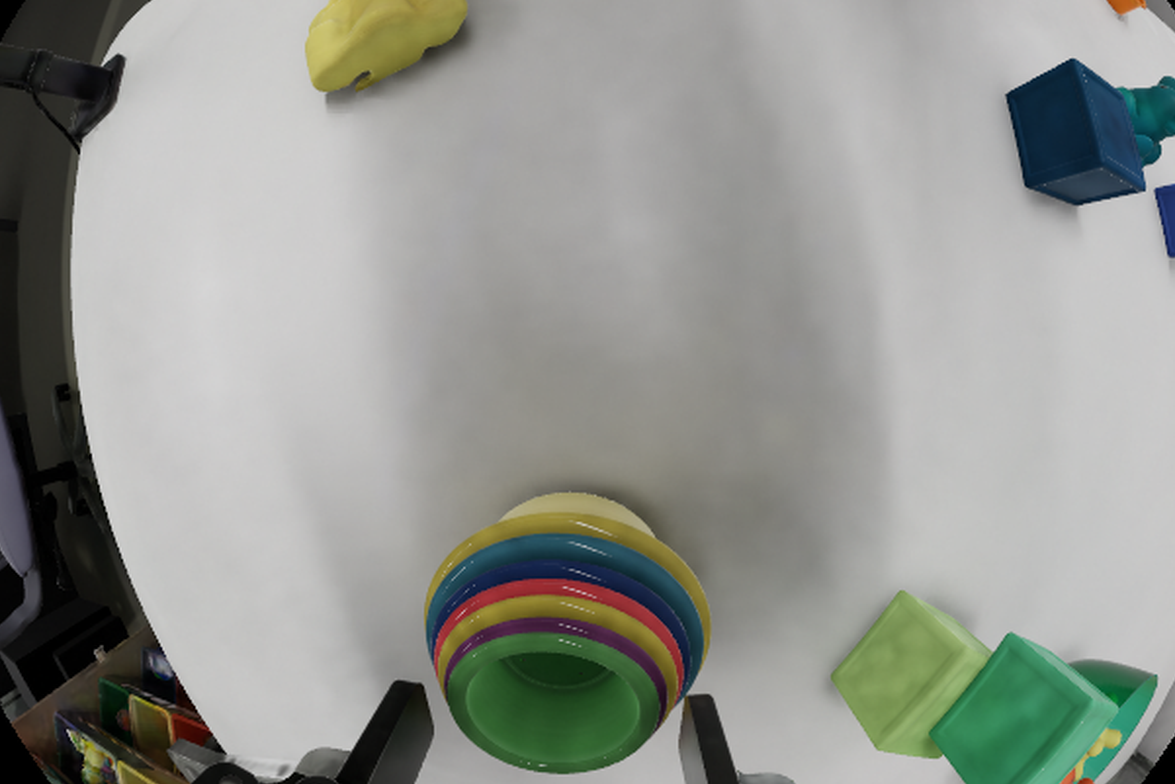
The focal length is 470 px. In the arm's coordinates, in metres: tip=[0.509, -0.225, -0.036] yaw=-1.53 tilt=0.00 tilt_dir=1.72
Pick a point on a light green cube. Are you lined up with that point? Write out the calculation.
Light green cube: pixel (943, 657)
Where the gripper would land: (558, 645)
Error right in the picture ~ 0.145 m
Error up in the picture ~ -0.025 m
Picture right, in the arm's axes = (cos(yaw), sin(yaw)) = (cos(-1.53), sin(-1.53)) = (0.041, -0.999)
Picture up, in the arm's axes = (-sin(yaw), cos(yaw)) = (0.999, 0.041)
Move = error right * picture right + error up * picture up = 0.145 * (0.041, -0.999) + (-0.025) * (0.999, 0.041) = (-0.019, -0.146) m
Goal = tip + move = (0.509, -0.225) + (-0.019, -0.146) = (0.490, -0.371) m
Distance to move = sqrt((-0.019)**2 + (-0.146)**2) = 0.147 m
Lined up (within 0.02 m)? 0.147 >= 0.02, so no
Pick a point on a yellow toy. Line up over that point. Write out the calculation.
Yellow toy: pixel (364, 40)
Where the gripper would land: (558, 645)
Error right in the picture ~ -0.070 m
Error up in the picture ~ 0.202 m
Picture right, in the arm's axes = (cos(yaw), sin(yaw)) = (cos(-1.53), sin(-1.53)) = (0.041, -0.999)
Picture up, in the arm's axes = (-sin(yaw), cos(yaw)) = (0.999, 0.041)
Move = error right * picture right + error up * picture up = -0.070 * (0.041, -0.999) + 0.202 * (0.999, 0.041) = (0.199, 0.078) m
Goal = tip + move = (0.509, -0.225) + (0.199, 0.078) = (0.708, -0.147) m
Distance to move = sqrt(0.199**2 + 0.078**2) = 0.214 m
Already lined up (within 0.02 m)? 0.214 >= 0.02, so no
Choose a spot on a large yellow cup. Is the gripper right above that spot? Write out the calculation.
Large yellow cup: pixel (585, 519)
Where the gripper would land: (558, 645)
Error right in the picture ~ 0.009 m
Error up in the picture ~ 0.047 m
Picture right, in the arm's axes = (cos(yaw), sin(yaw)) = (cos(-1.53), sin(-1.53)) = (0.041, -0.999)
Picture up, in the arm's axes = (-sin(yaw), cos(yaw)) = (0.999, 0.041)
Move = error right * picture right + error up * picture up = 0.009 * (0.041, -0.999) + 0.047 * (0.999, 0.041) = (0.047, -0.007) m
Goal = tip + move = (0.509, -0.225) + (0.047, -0.007) = (0.556, -0.232) m
Distance to move = sqrt(0.047**2 + (-0.007)**2) = 0.048 m
Lined up (within 0.02 m)? 0.048 >= 0.02, so no
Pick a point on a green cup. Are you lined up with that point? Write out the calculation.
Green cup: pixel (550, 698)
Where the gripper would land: (558, 645)
Error right in the picture ~ -0.003 m
Error up in the picture ~ -0.021 m
Picture right, in the arm's axes = (cos(yaw), sin(yaw)) = (cos(-1.53), sin(-1.53)) = (0.041, -0.999)
Picture up, in the arm's axes = (-sin(yaw), cos(yaw)) = (0.999, 0.041)
Move = error right * picture right + error up * picture up = -0.003 * (0.041, -0.999) + (-0.021) * (0.999, 0.041) = (-0.021, 0.002) m
Goal = tip + move = (0.509, -0.225) + (-0.021, 0.002) = (0.488, -0.223) m
Distance to move = sqrt((-0.021)**2 + 0.002**2) = 0.021 m
Lined up (within 0.02 m)? 0.021 >= 0.02, so no
